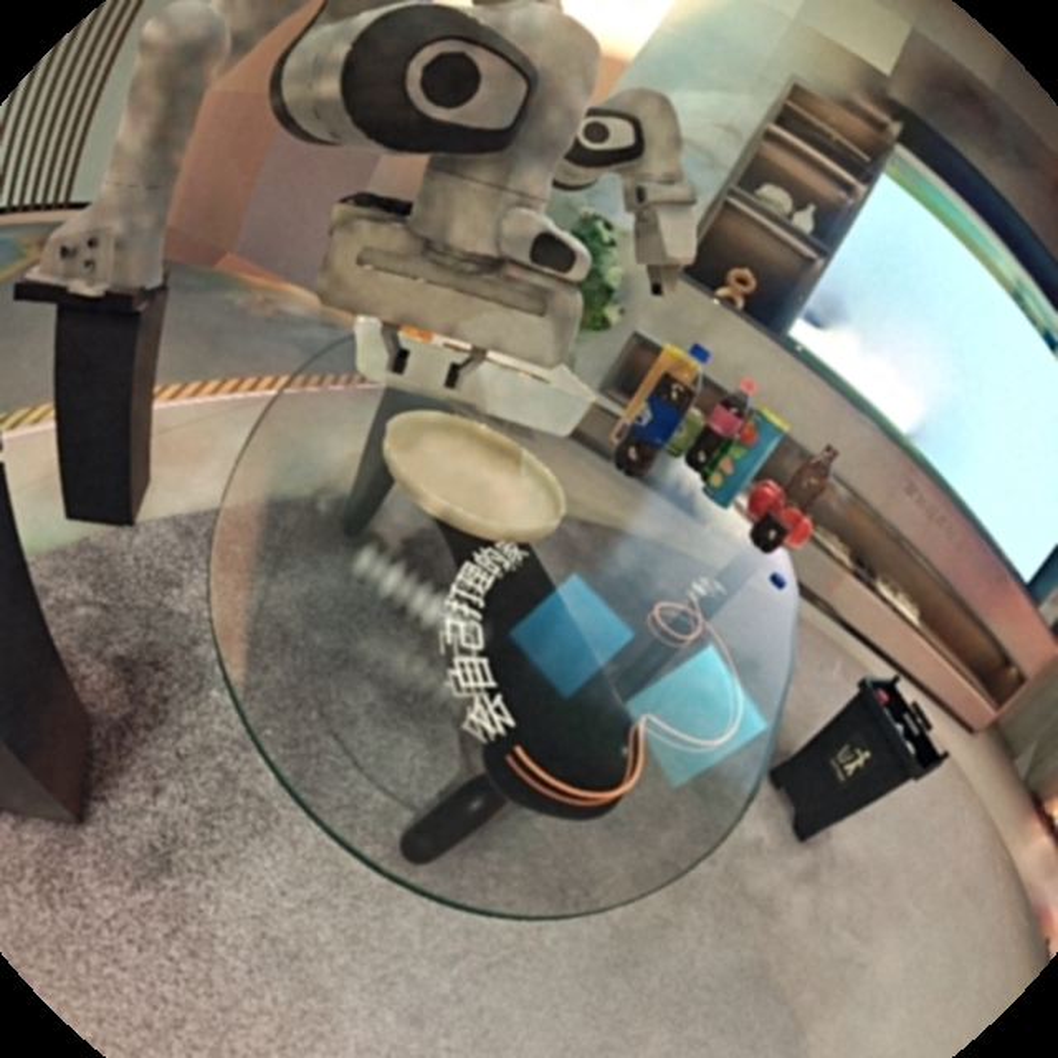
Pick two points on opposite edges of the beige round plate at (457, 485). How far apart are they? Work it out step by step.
True span ~ 19.2 cm
Edges: (383, 433), (560, 521)
Span in pixels = sqrt((560 - 383)**2 + (521 - 433)**2) = 198 px
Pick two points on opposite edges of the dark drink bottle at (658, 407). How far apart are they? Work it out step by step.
True span ~ 6.2 cm
Edges: (644, 398), (681, 422)
Span in pixels = sqrt((681 - 644)**2 + (422 - 398)**2) = 44 px
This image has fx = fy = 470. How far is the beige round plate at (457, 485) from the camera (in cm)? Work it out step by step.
Distance from the camera = focal length * true span / span in pixels = 470 * 19.2 / 198 = 45.6 cm
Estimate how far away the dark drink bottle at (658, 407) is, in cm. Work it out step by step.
Distance from the camera = focal length * true span / span in pixels = 470 * 6.2 / 44 = 66.2 cm
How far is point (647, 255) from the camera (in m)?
0.539
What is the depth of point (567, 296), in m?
0.296
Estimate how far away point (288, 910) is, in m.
0.337
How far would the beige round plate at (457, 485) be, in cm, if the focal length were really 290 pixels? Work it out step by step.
Distance from the camera = focal length * true span / span in pixels = 290 * 19.2 / 198 = 28.1 cm
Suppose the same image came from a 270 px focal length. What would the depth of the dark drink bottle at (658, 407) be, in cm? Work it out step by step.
Distance from the camera = focal length * true span / span in pixels = 270 * 6.2 / 44 = 38.0 cm
